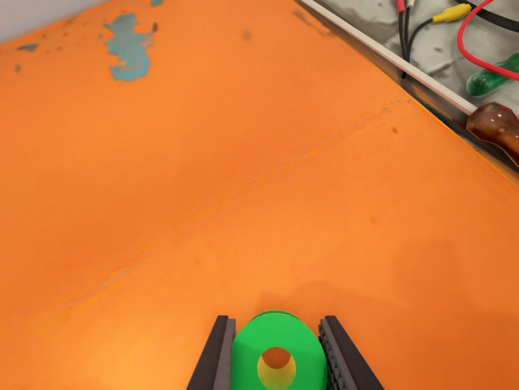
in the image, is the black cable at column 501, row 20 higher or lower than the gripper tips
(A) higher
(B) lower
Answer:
A
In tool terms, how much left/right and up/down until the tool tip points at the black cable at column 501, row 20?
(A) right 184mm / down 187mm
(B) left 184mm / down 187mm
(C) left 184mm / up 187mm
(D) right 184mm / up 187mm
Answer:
D
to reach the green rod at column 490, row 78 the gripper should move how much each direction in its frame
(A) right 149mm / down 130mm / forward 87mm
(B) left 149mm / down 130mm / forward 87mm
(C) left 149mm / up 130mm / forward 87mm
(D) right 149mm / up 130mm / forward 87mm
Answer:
D
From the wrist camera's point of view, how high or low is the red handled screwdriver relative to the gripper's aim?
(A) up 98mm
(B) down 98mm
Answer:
A
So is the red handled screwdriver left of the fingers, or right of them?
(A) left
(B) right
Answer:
B
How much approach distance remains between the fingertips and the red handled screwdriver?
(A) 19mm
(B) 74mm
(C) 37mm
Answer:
B
